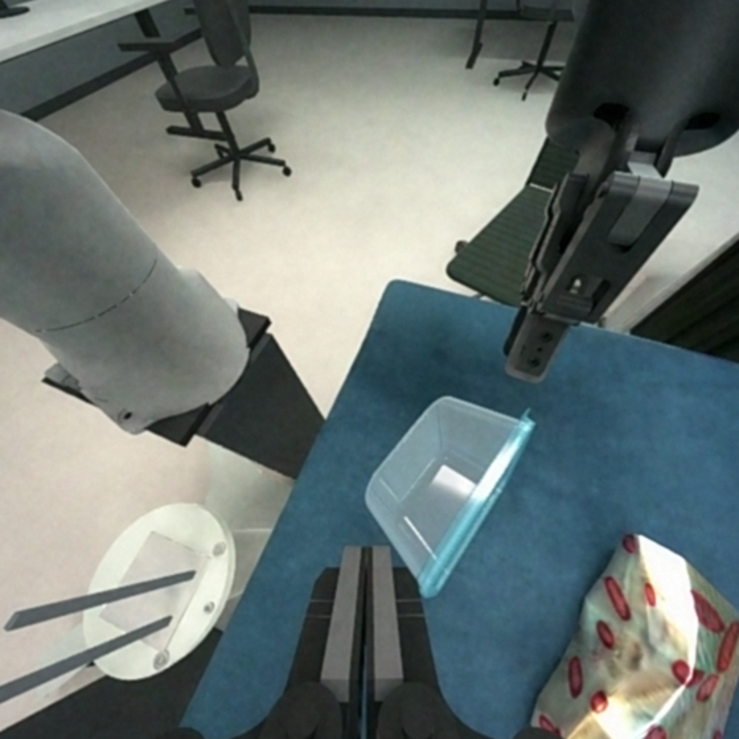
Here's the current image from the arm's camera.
closest to cam between the clear plastic container @ column 454, row 431 and the surface at column 521, row 267? Answer: The clear plastic container @ column 454, row 431.
what is distance of the surface at column 160, row 266 to the camera Answer: 23.3 centimetres.
At what distance from the camera does the surface at column 625, row 146 appear? Answer: 10.3 centimetres.
So how far is the surface at column 625, row 146 from the surface at column 676, row 664? Answer: 27.9 centimetres.
